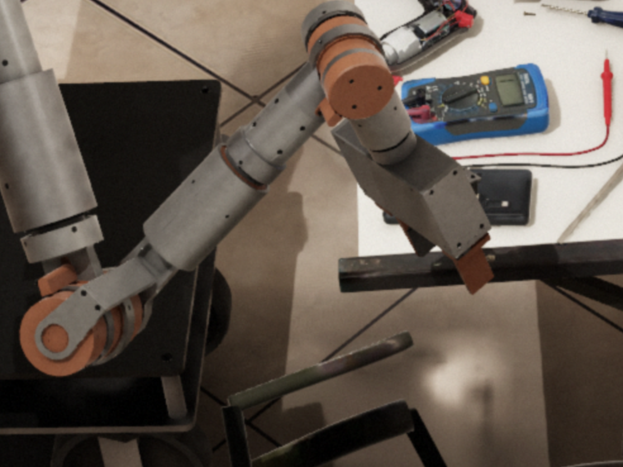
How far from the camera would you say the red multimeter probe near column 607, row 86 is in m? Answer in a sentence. The picture puts the red multimeter probe near column 607, row 86 at a depth of 2.77 metres.
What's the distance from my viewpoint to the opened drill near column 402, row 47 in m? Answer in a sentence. Measured from the camera, the opened drill near column 402, row 47 is 2.81 metres away.
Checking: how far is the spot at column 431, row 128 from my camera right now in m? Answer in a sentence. Relative to the camera, the spot at column 431, row 128 sits at a depth of 2.72 metres.
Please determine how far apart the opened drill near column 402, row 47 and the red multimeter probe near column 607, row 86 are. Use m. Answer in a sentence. The distance separating the opened drill near column 402, row 47 and the red multimeter probe near column 607, row 86 is roughly 0.21 metres.
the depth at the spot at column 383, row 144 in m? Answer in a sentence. Relative to the camera, the spot at column 383, row 144 sits at a depth of 2.35 metres.
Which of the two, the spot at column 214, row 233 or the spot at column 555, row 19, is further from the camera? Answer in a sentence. Measured from the camera, the farther of the spot at column 214, row 233 and the spot at column 555, row 19 is the spot at column 555, row 19.
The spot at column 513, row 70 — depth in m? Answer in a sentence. The spot at column 513, row 70 has a depth from the camera of 2.77 metres.
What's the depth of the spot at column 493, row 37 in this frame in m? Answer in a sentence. The estimated depth of the spot at column 493, row 37 from the camera is 2.86 metres.
